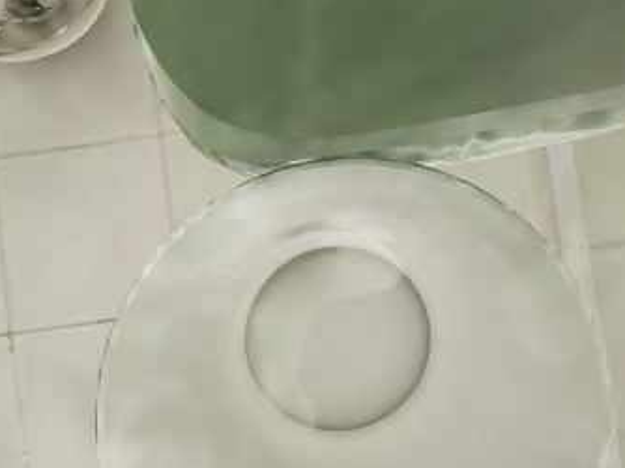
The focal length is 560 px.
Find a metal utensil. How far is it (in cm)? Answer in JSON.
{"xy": [30, 10], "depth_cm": 33.9}
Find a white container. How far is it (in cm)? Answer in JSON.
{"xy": [373, 442], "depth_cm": 31.2}
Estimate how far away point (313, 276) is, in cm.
34.8
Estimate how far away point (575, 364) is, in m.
0.159
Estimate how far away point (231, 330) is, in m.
0.302
